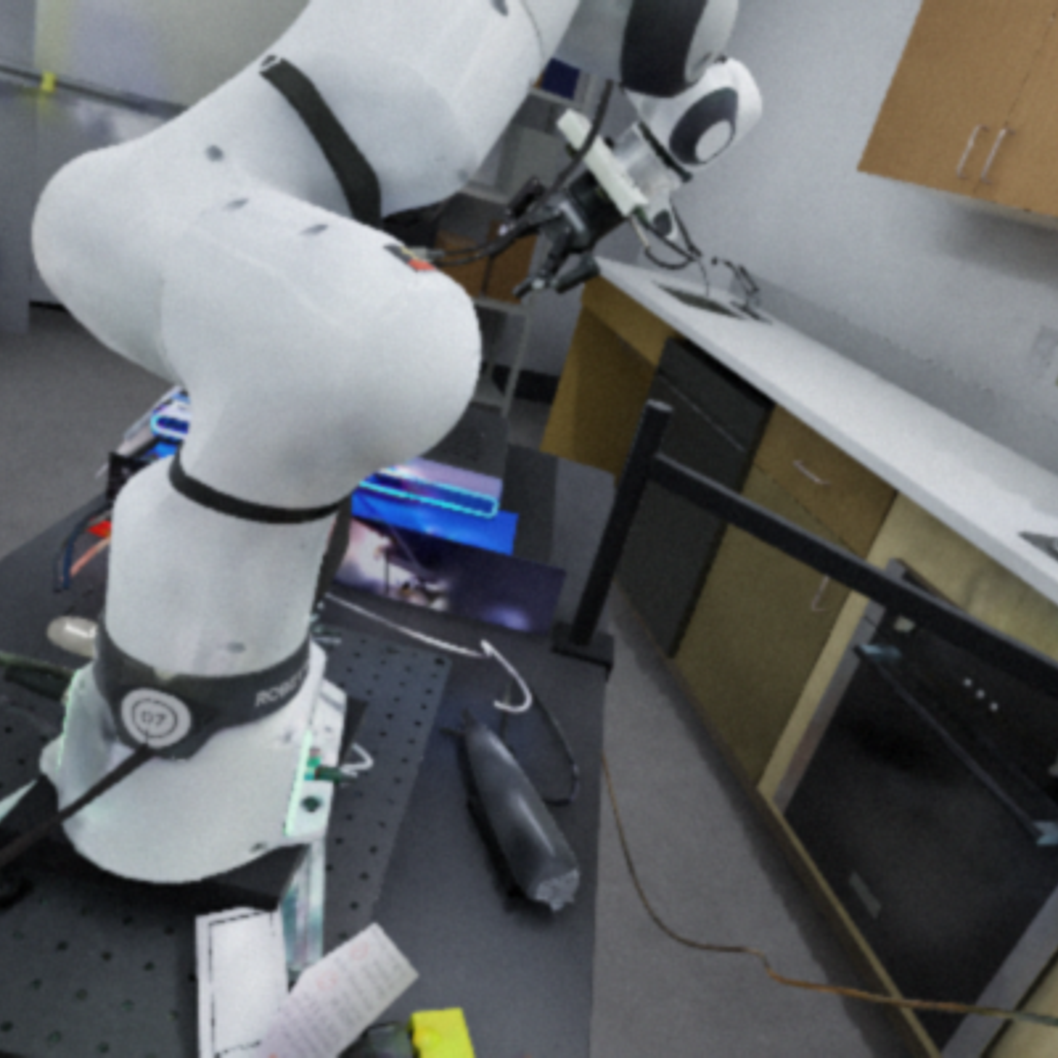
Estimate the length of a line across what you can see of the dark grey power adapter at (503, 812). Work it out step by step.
Actual span ≈ 5.3 cm
Opposite edges: (476, 826), (536, 796)
Span in pixels = √((536 - 476)² + (826 - 796)²) = 67 px
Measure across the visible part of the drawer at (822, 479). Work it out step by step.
Actual span ≈ 14.7 cm
Opposite edges: (804, 505), (843, 450)
Span in pixels = √((843 - 804)² + (505 - 450)²) = 67 px
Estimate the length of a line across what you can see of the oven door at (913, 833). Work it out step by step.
Actual span ≈ 59.1 cm
Opposite edges: (804, 732), (1055, 965)
Span in pixels = √((1055 - 804)² + (965 - 732)²) = 342 px
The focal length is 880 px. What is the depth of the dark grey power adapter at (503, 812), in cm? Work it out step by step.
Depth = focal length · actual span / span in pixels = 880 · 5.3 / 67 = 69.6 cm
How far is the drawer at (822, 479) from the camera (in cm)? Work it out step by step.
Depth = focal length · actual span / span in pixels = 880 · 14.7 / 67 = 193.1 cm
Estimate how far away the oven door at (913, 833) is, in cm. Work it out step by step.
Depth = focal length · actual span / span in pixels = 880 · 59.1 / 342 = 152.1 cm
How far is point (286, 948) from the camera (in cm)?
52.0
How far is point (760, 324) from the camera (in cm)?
286.9
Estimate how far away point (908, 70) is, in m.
2.13
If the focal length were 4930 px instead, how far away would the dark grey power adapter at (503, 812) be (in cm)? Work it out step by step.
Depth = focal length · actual span / span in pixels = 4930 · 5.3 / 67 = 390.0 cm
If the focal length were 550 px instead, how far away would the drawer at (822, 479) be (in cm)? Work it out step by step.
Depth = focal length · actual span / span in pixels = 550 · 14.7 / 67 = 120.7 cm
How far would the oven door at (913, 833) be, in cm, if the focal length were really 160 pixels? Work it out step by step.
Depth = focal length · actual span / span in pixels = 160 · 59.1 / 342 = 27.6 cm
